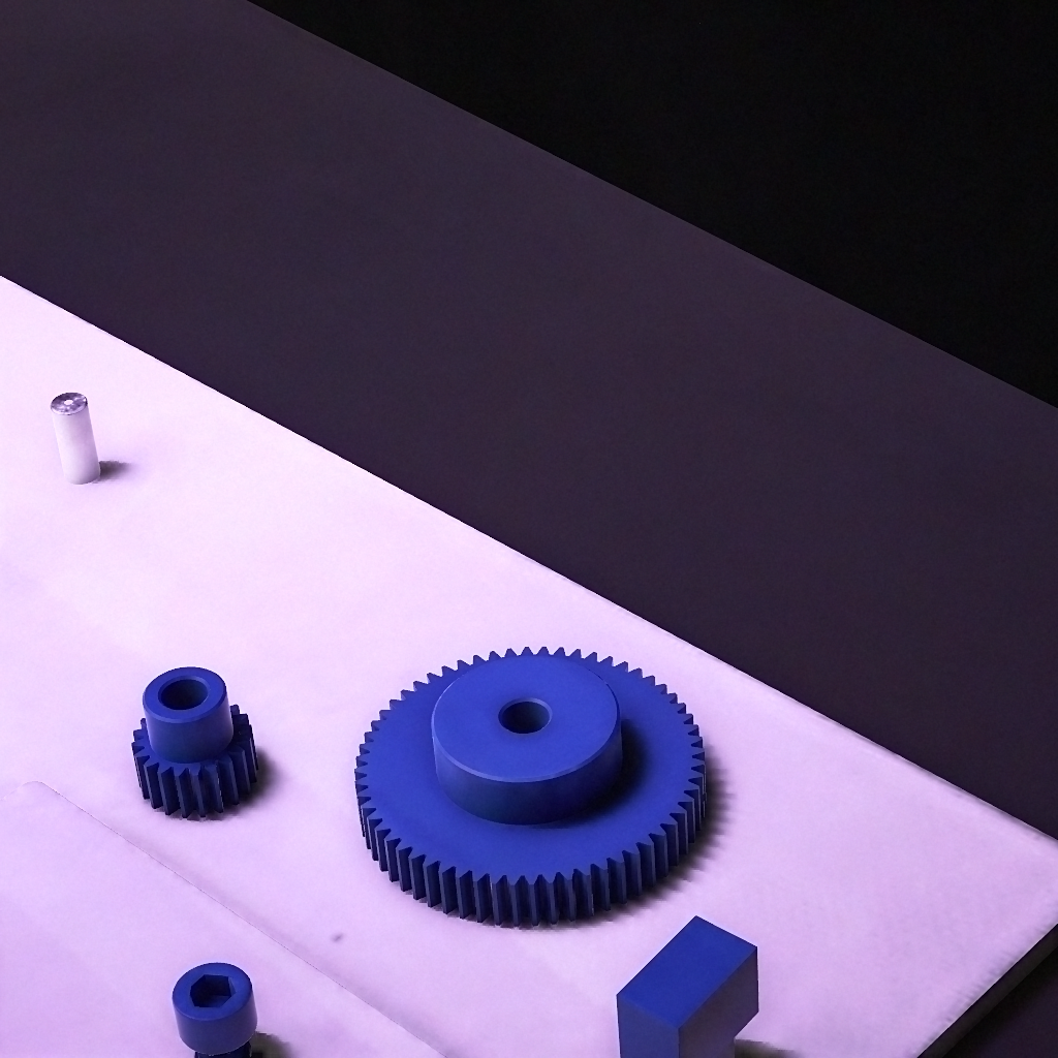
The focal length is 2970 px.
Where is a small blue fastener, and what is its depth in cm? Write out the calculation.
Pixel: (213, 1025)
Edge pixels: (175, 1019), (255, 1006)
Span in the image = sqrt((255 - 175)^2 + (1019 - 1006)^2) = 81 px
True span: about 1.2 cm
Distance = focal length * true span / span in the image = 2970 * 1.2 / 81 = 44.0 cm
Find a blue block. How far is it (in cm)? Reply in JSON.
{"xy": [693, 970], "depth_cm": 46.3}
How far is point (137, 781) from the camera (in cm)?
54.5
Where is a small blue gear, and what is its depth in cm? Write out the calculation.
Pixel: (214, 742)
Edge pixels: (177, 667), (207, 812)
Span in the image = sqrt((207 - 177)^2 + (812 - 667)^2) = 148 px
True span: about 2.7 cm
Distance = focal length * true span / span in the image = 2970 * 2.7 / 148 = 54.2 cm
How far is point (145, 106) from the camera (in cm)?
75.7
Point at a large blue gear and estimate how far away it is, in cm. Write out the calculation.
Pixel: (576, 766)
Edge pixels: (355, 786), (705, 786)
Span in the image = 705 - 355 = 350 px
True span: about 6.2 cm
Distance = focal length * true span / span in the image = 2970 * 6.2 / 350 = 52.6 cm
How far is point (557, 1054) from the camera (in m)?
0.487
